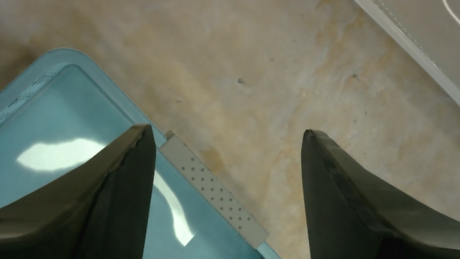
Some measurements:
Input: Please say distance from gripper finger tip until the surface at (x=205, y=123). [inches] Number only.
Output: 7.6
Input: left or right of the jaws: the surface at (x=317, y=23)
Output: right
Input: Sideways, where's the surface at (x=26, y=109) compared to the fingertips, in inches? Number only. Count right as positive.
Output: -4.8
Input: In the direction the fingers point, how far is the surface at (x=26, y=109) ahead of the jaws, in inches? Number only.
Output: 3.9
